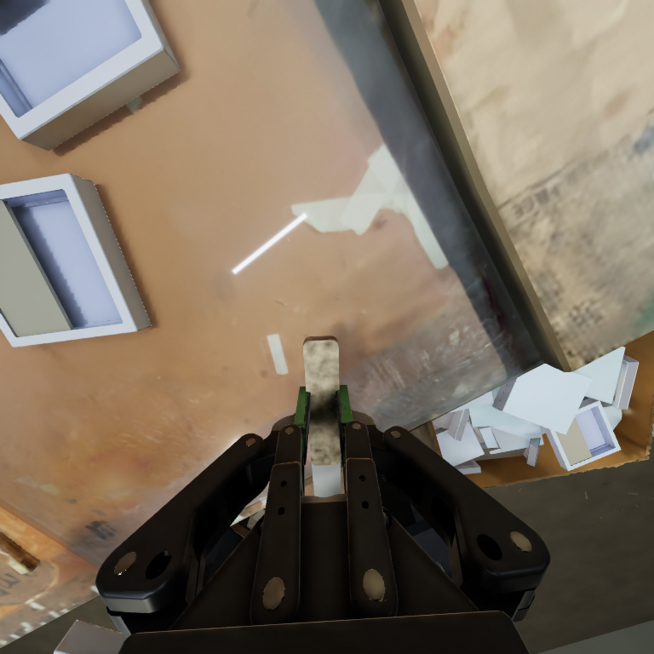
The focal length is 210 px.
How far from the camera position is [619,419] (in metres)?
0.503

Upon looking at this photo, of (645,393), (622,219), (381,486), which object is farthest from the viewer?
(645,393)

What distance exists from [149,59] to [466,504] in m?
0.286

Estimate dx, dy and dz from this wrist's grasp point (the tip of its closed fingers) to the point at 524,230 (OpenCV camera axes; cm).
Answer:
(15.0, -12.6, 0.1)

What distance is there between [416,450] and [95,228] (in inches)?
10.44

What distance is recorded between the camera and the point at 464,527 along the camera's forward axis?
6.5cm

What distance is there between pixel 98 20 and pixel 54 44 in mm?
35

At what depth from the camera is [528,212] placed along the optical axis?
0.150m

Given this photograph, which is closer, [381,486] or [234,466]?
[234,466]

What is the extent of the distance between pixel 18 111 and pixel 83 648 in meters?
0.431

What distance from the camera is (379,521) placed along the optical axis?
65 millimetres

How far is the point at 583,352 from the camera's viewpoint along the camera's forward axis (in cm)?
18.3

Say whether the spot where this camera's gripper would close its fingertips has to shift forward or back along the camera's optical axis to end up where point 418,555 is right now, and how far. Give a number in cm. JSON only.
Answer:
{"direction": "back", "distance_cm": 9.1}

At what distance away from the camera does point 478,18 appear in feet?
0.395

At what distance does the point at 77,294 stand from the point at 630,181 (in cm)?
44.8

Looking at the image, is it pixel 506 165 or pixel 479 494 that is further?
pixel 506 165

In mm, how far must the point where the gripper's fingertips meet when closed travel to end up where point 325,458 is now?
50

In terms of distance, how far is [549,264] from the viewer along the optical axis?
16.1cm

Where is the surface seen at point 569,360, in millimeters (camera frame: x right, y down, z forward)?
(218, 30, 185)

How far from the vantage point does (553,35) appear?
0.401 feet

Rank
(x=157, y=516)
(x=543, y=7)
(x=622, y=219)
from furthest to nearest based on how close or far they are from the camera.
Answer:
(x=622, y=219)
(x=543, y=7)
(x=157, y=516)

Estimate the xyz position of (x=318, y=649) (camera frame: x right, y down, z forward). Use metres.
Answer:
(-0.001, 0.039, 0.025)

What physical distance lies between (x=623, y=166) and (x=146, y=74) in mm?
329

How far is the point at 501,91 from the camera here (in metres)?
0.130

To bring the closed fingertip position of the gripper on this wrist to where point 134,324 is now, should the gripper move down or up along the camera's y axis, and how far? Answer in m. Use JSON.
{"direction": "up", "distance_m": 0.056}

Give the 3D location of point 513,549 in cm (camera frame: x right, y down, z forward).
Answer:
(5.4, 6.5, 6.0)

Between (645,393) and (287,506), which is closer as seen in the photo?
(287,506)
